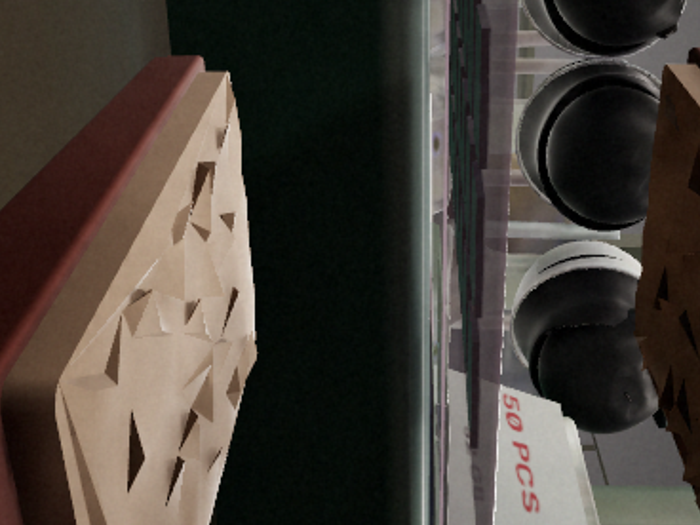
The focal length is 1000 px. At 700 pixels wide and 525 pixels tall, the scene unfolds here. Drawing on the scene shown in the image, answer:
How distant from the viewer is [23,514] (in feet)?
0.12

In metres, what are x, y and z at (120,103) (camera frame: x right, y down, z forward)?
(-0.014, -0.010, 0.061)

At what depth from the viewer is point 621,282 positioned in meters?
0.64

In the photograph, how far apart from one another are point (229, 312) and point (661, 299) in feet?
0.09

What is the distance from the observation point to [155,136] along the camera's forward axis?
57 millimetres

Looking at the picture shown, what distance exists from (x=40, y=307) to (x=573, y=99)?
0.58 metres

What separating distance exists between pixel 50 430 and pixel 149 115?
0.090 ft

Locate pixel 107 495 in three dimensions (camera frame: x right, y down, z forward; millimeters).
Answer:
(-10, 9, 40)

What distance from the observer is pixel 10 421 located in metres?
0.04

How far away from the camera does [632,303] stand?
2.067ft

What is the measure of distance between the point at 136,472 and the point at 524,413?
464 millimetres

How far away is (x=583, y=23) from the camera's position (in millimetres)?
553

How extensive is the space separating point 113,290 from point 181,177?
1.3 centimetres

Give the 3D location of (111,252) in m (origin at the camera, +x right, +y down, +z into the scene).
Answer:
(-0.011, 0.000, 0.045)

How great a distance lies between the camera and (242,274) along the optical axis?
7.2 cm

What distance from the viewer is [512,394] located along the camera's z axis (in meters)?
0.51

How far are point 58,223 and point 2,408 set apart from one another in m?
0.01

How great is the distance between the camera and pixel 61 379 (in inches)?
1.44
